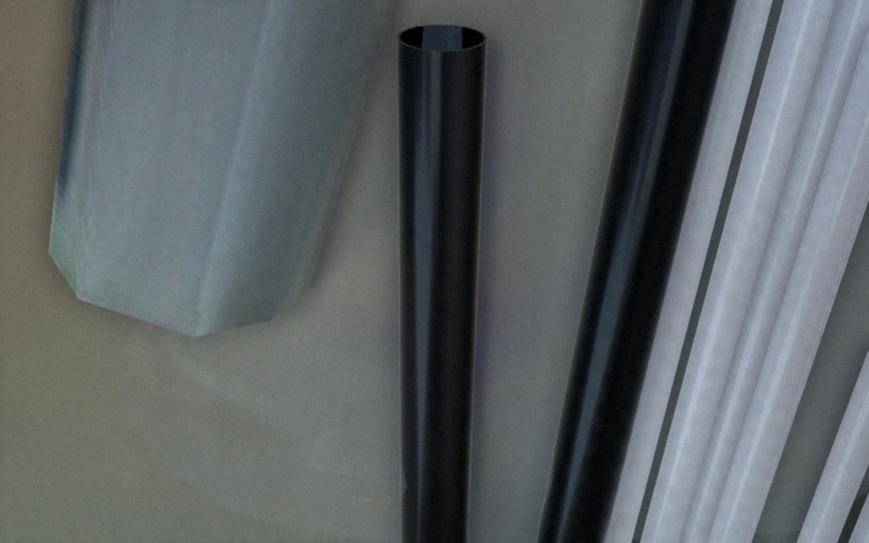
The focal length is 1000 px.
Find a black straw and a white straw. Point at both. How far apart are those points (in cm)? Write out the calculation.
Black straw: pixel (447, 237), depth ≈ 13.4 cm
White straw: pixel (798, 335), depth ≈ 14.3 cm
Gap in the image plane ≈ 5.2 cm
Depth gap = 14.3 - 13.4 = 0.9 cm
Distance = √(gap in the image plane² + depth gap²) = √(5.2² + 0.9²) = 5.3 cm
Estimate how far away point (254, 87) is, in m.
0.115
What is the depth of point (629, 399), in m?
0.149
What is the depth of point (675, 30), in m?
0.120
